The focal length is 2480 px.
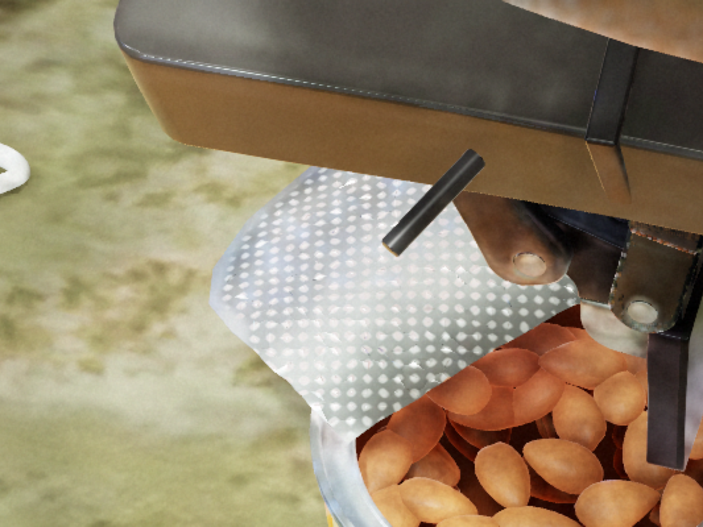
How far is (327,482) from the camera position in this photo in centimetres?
44.8

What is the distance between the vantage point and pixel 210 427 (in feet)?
1.779

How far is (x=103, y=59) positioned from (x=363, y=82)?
1.261 feet

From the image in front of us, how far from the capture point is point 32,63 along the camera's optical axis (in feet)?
2.060

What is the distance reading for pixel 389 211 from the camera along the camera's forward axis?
48.4 centimetres

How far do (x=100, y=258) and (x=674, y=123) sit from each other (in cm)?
35.0

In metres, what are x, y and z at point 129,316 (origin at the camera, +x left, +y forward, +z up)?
(0.050, 0.566, -0.012)

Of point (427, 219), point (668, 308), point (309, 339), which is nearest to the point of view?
point (427, 219)

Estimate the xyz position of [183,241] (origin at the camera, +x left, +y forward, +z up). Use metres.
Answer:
(0.039, 0.581, 0.005)

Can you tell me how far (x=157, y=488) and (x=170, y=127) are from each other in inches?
10.69

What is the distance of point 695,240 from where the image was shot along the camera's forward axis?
14.82 inches

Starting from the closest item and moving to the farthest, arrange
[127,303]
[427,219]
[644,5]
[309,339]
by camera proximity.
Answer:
[644,5] → [427,219] → [309,339] → [127,303]

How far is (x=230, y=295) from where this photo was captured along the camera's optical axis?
0.476 m

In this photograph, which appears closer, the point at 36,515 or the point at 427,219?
the point at 427,219

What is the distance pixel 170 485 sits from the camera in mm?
532

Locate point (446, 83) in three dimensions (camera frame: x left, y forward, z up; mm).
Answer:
(-9, 247, 18)

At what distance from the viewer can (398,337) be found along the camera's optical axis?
46.4 centimetres

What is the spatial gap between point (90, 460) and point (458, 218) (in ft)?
0.361

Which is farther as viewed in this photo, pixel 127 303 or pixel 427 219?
pixel 127 303

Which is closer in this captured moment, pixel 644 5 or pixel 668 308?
pixel 644 5

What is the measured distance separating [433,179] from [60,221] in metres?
0.334

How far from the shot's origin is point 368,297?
1.541ft

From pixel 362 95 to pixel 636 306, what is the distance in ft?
0.517
